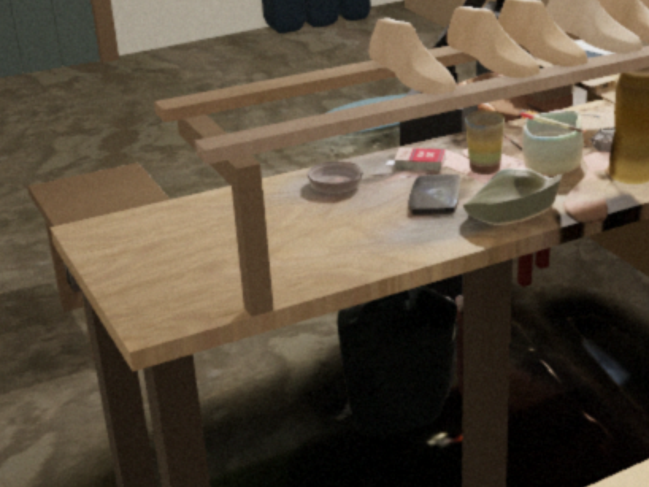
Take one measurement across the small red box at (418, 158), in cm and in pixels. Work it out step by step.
True size ≈ 9.5 cm
Edges: (395, 158), (445, 160)
Size in the image = √((445 - 395)² + (160 - 158)²) = 50 px
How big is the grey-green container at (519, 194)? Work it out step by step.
True size ≈ 14.4 cm
Edges: (473, 196), (555, 196)
Size in the image = 555 - 473 = 82 px
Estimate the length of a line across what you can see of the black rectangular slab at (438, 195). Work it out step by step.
True size ≈ 8.9 cm
Edges: (409, 195), (460, 195)
Size in the image = 460 - 409 = 51 px
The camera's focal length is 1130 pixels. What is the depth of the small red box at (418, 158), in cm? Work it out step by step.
Depth = focal length · true size / size in the image = 1130 · 9.5 / 50 = 214.7 cm
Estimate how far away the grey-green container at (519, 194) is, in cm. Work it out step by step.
Depth = focal length · true size / size in the image = 1130 · 14.4 / 82 = 198.4 cm
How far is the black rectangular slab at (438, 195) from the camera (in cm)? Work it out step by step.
Depth = focal length · true size / size in the image = 1130 · 8.9 / 51 = 197.2 cm
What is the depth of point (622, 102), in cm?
198.9
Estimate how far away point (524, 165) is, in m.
2.13
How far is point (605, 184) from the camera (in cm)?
205.6
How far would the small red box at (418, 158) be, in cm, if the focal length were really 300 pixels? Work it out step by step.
Depth = focal length · true size / size in the image = 300 · 9.5 / 50 = 57.0 cm
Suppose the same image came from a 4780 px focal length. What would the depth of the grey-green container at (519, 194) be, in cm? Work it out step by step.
Depth = focal length · true size / size in the image = 4780 · 14.4 / 82 = 839.4 cm
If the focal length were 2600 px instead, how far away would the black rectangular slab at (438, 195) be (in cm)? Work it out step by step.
Depth = focal length · true size / size in the image = 2600 · 8.9 / 51 = 453.7 cm
